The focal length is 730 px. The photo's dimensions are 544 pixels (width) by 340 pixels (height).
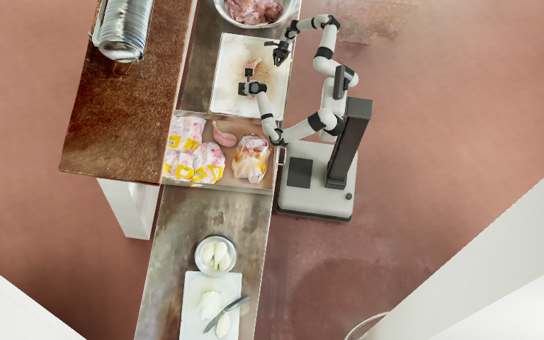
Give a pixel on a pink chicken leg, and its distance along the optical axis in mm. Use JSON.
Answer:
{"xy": [229, 142], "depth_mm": 3968}

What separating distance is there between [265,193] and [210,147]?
0.386 m

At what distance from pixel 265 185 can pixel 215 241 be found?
40.2 cm

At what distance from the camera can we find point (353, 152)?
4143mm

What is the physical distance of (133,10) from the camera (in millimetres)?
3635

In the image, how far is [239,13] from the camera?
13.862ft

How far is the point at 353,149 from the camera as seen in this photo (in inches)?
161.34

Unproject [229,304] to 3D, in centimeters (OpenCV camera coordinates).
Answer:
(-21.0, 67.3, 365.4)

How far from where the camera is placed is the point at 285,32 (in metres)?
4.066

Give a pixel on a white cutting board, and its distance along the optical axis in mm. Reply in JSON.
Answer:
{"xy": [217, 284], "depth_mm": 3708}

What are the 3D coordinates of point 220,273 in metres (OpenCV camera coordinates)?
(-0.259, 0.521, 3.702)

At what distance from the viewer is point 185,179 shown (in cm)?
384.8

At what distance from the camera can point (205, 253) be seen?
373.3cm

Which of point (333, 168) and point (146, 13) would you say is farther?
point (333, 168)

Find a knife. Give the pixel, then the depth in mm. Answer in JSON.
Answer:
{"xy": [246, 297], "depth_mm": 3671}

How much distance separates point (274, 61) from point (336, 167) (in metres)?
0.756

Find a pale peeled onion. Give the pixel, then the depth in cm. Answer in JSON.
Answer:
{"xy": [210, 251], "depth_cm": 373.6}

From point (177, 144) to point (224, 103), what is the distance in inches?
14.64

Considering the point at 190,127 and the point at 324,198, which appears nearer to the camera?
the point at 190,127

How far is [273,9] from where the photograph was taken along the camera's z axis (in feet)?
13.961

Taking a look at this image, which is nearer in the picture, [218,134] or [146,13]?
[146,13]
